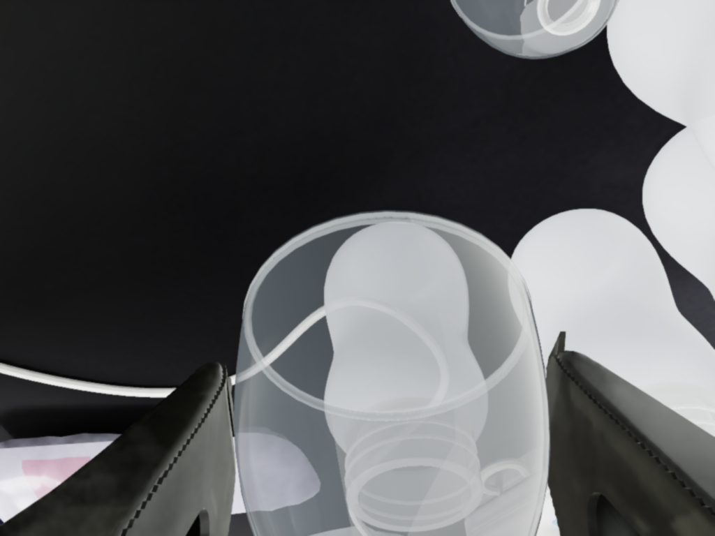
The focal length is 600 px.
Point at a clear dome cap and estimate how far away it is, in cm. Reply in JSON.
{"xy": [396, 359], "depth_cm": 6.4}
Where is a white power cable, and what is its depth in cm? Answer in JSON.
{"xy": [64, 384], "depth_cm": 27.6}
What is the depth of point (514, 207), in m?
0.22
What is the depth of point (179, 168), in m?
0.21
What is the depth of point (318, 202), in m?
0.22
